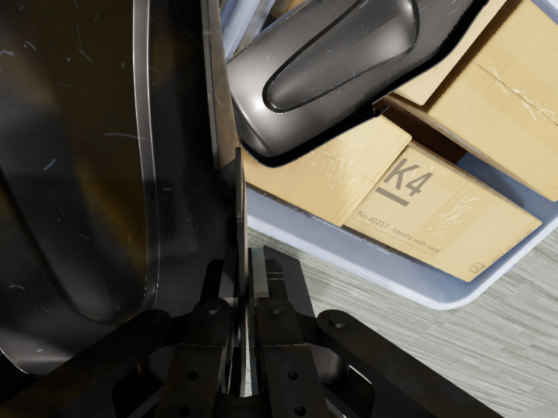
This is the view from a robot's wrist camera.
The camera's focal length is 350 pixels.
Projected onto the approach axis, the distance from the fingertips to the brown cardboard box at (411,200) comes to 357 mm.
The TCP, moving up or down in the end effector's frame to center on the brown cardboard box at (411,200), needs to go 110 mm down.
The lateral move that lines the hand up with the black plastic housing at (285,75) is 47 mm to the right.
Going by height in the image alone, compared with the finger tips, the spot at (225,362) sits lower.
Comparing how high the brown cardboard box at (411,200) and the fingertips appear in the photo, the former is higher.
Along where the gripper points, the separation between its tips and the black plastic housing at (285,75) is 321 mm.
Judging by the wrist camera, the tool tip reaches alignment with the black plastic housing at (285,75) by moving up.
